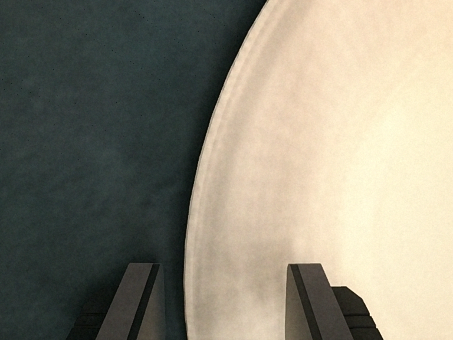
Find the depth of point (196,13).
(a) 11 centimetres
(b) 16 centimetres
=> (a) 11 centimetres
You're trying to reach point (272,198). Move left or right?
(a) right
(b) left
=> (a) right
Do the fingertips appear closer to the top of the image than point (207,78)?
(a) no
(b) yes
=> (a) no
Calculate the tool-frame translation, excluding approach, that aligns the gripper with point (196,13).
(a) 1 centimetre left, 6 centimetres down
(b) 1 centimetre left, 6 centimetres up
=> (b) 1 centimetre left, 6 centimetres up
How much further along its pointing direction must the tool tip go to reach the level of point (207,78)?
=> 2 centimetres
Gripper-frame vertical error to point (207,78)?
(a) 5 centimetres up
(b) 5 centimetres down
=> (a) 5 centimetres up
